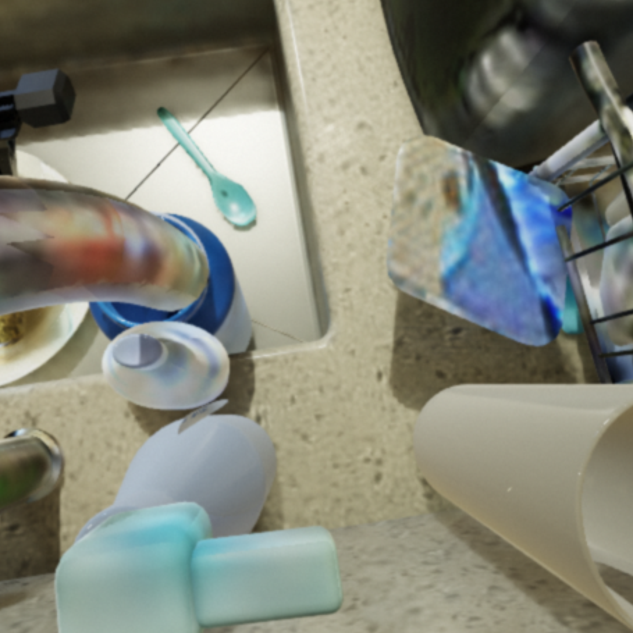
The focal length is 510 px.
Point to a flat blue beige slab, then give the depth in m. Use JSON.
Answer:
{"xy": [444, 217], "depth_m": 0.338}

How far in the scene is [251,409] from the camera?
0.395 meters

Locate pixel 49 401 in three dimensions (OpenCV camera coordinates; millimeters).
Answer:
(-206, 65, 381)

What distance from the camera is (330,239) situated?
41.9cm

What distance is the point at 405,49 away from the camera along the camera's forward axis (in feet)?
1.393

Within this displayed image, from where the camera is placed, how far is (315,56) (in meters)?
0.441

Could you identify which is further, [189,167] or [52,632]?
[189,167]

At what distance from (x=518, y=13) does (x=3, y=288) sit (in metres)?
0.314

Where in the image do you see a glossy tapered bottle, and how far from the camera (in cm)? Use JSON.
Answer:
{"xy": [155, 361], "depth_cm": 20.4}

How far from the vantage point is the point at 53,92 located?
416mm

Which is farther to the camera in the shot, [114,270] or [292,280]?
[292,280]

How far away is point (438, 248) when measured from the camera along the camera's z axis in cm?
33.4

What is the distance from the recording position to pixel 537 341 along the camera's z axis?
33.3 centimetres

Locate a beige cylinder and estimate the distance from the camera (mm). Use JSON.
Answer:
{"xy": [514, 452], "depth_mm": 238}

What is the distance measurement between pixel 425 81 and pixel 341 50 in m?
0.085

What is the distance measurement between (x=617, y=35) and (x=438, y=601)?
0.300 metres

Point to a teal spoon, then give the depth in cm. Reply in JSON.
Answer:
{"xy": [231, 195], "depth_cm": 58.2}

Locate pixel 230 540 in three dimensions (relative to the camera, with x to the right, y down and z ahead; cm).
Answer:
(-2.2, 5.5, 12.8)

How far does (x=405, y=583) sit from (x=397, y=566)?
0.080 feet

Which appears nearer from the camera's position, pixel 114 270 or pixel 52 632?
pixel 114 270

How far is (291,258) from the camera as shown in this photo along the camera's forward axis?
58.2 cm
